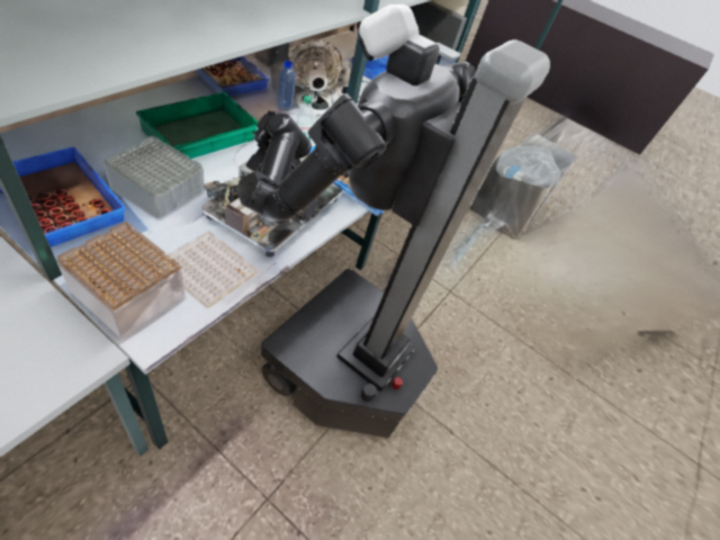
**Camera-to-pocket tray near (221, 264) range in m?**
1.35

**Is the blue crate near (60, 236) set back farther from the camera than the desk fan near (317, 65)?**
No

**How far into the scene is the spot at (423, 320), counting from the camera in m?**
2.33

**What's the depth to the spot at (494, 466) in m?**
1.90

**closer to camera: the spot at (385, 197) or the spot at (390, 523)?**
spot at (385, 197)

